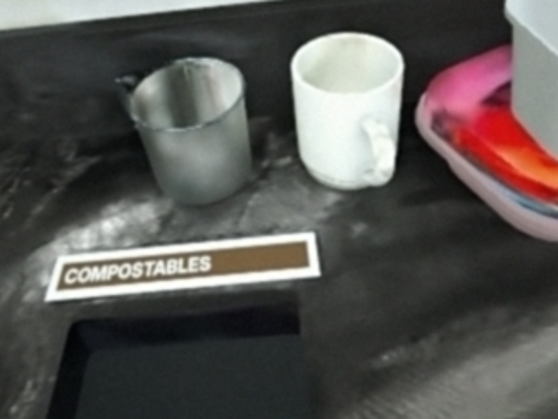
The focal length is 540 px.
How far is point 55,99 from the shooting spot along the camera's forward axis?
1.450ft

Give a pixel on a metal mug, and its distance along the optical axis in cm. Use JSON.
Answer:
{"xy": [195, 149], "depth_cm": 36.5}

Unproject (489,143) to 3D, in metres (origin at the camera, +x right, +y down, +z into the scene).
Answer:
(0.137, -0.047, 0.361)

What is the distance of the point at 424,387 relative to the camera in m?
0.32

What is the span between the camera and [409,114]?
46.0 centimetres

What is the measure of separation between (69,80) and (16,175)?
0.304 feet

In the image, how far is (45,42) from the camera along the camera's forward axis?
39.9cm

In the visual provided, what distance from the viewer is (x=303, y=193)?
412mm

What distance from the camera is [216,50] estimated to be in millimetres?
416

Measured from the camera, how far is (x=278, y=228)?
1.291 ft

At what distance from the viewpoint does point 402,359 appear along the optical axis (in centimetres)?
32.9

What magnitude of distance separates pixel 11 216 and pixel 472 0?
1.282 feet

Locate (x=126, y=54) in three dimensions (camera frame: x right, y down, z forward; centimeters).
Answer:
(-12.3, -12.6, 41.2)

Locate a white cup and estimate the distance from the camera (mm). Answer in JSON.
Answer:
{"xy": [334, 114], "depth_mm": 350}

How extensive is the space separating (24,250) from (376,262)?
0.25 m

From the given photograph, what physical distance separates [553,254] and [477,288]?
0.06 metres
